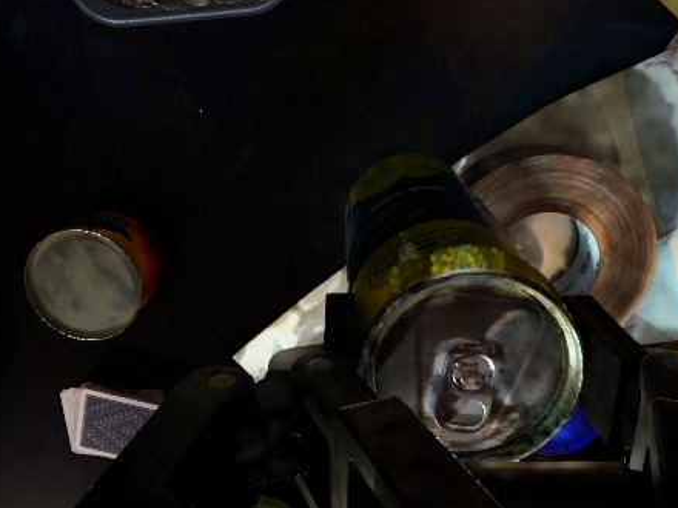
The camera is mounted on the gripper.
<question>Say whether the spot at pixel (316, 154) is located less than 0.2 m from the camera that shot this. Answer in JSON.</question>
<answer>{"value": false}</answer>
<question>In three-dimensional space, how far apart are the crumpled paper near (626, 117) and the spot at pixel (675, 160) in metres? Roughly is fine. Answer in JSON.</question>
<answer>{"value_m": 0.05}</answer>
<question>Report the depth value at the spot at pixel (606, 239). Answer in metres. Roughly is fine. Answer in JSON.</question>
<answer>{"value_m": 0.44}</answer>
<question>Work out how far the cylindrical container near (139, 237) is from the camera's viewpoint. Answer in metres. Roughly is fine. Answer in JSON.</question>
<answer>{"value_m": 0.47}</answer>
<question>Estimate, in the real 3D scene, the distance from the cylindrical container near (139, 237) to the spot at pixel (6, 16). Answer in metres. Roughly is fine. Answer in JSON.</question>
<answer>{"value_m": 0.18}</answer>
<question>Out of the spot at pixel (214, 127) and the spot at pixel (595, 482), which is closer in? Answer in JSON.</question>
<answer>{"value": "spot at pixel (595, 482)"}</answer>
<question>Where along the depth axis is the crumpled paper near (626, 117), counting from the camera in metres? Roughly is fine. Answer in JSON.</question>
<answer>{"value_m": 0.46}</answer>
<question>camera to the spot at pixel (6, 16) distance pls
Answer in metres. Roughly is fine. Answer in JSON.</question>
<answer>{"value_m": 0.45}</answer>
